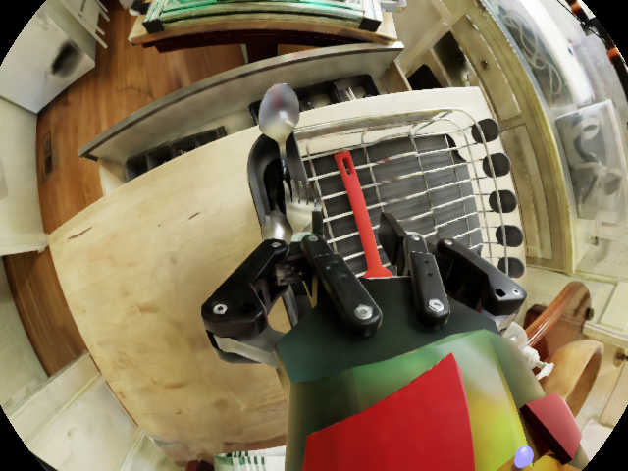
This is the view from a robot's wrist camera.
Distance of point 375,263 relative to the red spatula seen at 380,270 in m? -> That's roughly 0.013 m.
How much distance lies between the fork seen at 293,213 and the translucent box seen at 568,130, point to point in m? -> The distance is about 1.018 m.
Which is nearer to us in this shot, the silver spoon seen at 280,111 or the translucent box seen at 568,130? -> The silver spoon, it seems.
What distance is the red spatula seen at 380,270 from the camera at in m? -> I'd say 0.350 m.
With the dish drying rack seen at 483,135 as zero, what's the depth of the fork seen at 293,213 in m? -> That's about -0.073 m.
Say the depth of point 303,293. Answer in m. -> The depth is 0.328 m.
